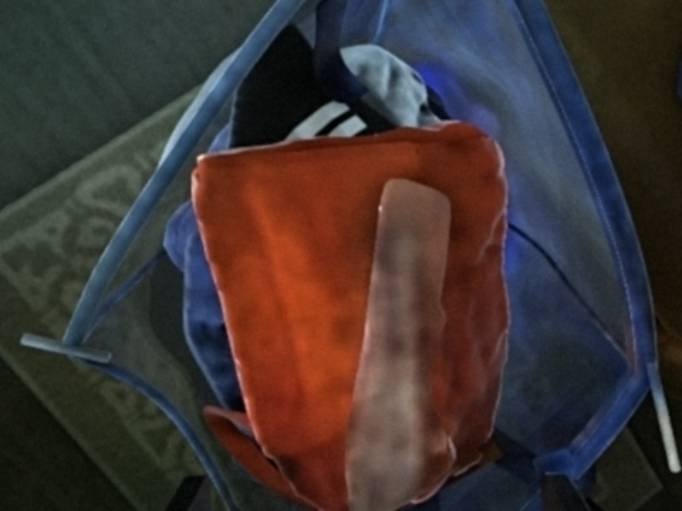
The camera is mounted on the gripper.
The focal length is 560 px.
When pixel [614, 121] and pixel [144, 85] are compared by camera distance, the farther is pixel [144, 85].
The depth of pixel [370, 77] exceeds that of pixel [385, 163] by thirteen centimetres.
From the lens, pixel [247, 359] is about thirty-three centimetres away.
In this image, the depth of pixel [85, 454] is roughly eighty-eight centimetres.
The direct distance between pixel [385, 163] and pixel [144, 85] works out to sixty-four centimetres.
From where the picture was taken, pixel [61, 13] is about eighty-one centimetres away.
